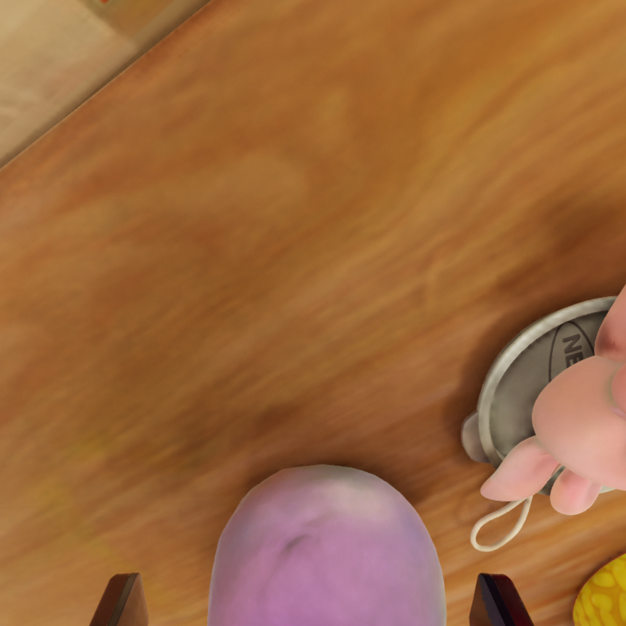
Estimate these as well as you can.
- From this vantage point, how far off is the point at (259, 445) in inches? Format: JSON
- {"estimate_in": 4.9}
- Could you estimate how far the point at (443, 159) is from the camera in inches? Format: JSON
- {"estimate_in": 3.8}
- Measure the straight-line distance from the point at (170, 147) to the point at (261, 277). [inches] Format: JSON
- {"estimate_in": 1.6}
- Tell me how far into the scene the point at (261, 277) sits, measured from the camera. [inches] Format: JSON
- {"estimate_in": 4.1}
